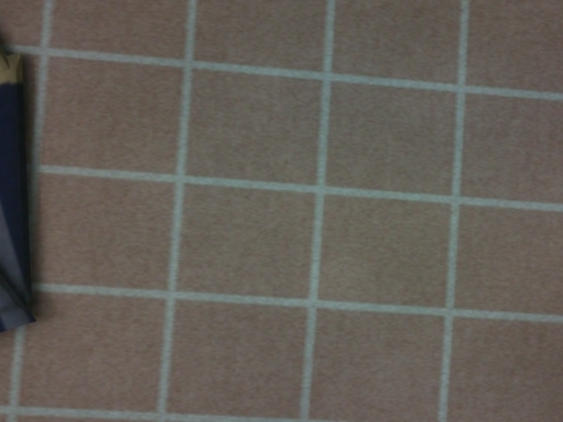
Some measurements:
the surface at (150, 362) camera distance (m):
0.20
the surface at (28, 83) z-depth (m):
0.21
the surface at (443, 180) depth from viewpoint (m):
0.21
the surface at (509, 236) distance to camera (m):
0.21
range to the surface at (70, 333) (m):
0.20
